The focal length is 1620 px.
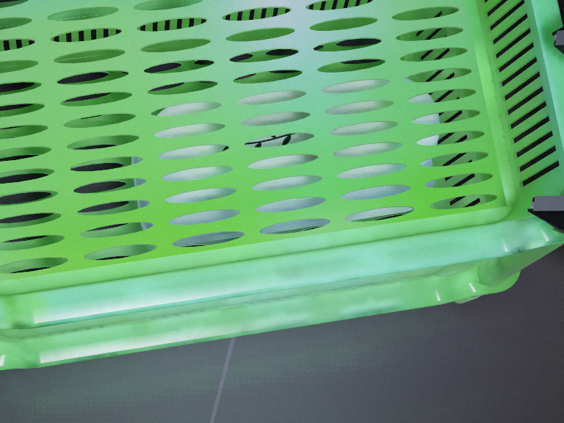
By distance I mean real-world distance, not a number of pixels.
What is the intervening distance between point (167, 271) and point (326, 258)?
79mm

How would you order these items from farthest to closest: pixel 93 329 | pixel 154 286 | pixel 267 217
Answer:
pixel 93 329 → pixel 267 217 → pixel 154 286

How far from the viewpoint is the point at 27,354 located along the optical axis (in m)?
0.82

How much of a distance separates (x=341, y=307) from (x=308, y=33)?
0.15 metres

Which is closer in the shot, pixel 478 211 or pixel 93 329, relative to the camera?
pixel 478 211

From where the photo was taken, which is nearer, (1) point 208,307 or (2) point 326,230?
(2) point 326,230

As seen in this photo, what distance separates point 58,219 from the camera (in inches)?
29.43

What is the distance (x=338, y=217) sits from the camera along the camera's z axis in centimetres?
76.5

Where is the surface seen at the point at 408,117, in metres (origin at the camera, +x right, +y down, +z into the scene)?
(0.061, -0.045, 0.780)

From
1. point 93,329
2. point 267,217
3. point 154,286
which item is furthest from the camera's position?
point 93,329

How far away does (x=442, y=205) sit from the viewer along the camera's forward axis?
0.91 metres

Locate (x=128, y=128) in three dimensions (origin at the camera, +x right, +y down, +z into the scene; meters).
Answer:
(-0.072, -0.039, 0.761)

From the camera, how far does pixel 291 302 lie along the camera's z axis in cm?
84.9

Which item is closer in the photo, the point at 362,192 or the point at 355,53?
the point at 355,53

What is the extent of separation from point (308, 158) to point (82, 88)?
14.3 centimetres

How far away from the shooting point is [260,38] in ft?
3.03

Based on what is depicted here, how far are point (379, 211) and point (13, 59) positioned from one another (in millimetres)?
231

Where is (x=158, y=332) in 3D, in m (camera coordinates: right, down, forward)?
(-0.064, 0.062, 0.837)

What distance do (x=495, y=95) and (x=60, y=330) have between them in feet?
0.88

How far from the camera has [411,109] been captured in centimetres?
78.1

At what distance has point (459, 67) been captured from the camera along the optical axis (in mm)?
789

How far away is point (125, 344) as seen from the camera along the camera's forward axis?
2.735ft

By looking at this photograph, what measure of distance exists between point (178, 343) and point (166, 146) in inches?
4.91
